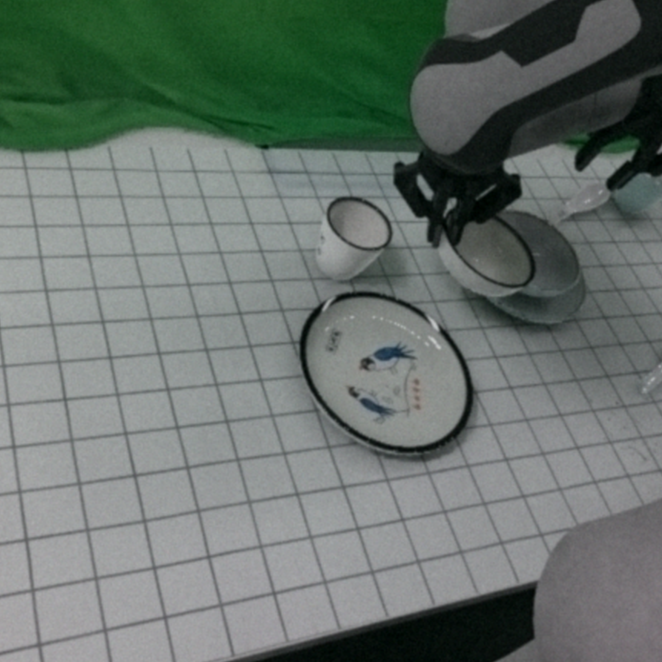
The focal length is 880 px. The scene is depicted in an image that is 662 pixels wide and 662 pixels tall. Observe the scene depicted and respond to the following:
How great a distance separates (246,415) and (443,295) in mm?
303

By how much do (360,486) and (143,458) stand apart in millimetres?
200

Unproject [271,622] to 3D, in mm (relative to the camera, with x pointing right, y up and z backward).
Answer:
(-48, -230, -721)

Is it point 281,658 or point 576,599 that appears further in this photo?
point 281,658

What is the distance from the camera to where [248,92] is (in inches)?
41.54

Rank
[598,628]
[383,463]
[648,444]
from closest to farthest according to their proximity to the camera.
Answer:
[598,628] < [383,463] < [648,444]

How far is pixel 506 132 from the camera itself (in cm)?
58.5

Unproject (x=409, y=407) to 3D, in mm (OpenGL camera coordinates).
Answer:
(78, -75, -889)

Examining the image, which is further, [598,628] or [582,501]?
[582,501]

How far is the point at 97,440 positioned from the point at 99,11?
459 mm

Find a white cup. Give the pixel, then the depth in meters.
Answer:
(346,223), 0.957 meters

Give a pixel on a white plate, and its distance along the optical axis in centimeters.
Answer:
(390, 350), 92.3 centimeters

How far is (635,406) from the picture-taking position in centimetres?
102.0

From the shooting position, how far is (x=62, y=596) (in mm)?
673

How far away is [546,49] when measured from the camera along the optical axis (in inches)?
20.60

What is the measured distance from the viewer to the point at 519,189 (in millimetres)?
846

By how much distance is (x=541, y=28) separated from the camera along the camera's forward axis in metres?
0.522

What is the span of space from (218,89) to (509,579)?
63.0 cm

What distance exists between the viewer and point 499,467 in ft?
2.941
